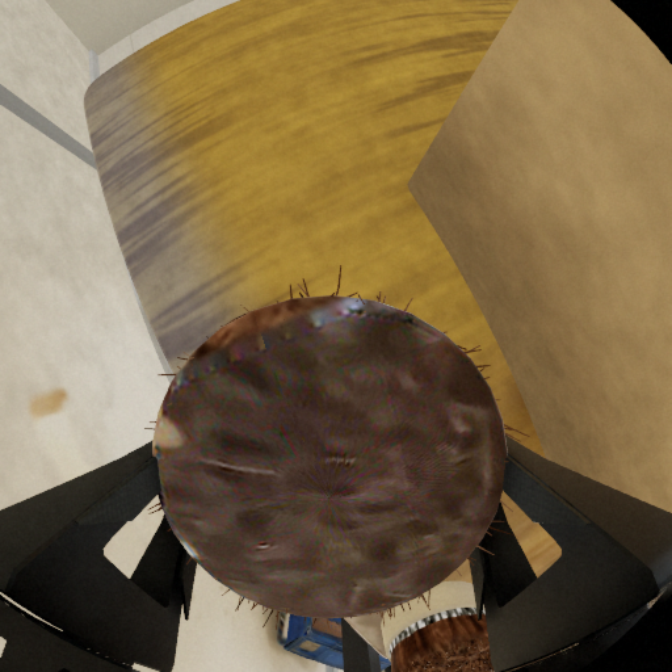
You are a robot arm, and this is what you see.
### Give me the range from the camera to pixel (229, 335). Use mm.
66mm

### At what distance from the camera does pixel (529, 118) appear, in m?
0.077m

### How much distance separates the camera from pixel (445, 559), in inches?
2.6in

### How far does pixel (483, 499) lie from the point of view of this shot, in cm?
6.6cm

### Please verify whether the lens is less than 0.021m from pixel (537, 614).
Nope

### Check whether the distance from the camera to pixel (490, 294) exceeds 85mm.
Yep

